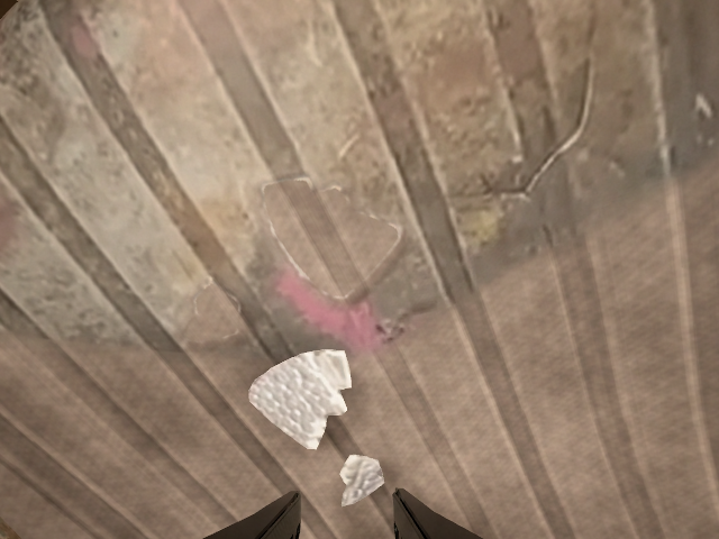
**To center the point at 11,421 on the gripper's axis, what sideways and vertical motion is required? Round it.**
16 cm to the left and 3 cm up.

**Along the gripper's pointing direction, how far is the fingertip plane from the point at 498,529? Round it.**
6 cm.

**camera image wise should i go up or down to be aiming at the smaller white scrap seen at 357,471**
Up.

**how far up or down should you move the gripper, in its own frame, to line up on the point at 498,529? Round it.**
5 cm down.

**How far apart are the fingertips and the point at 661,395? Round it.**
16 cm.

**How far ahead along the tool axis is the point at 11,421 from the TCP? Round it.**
1 cm.

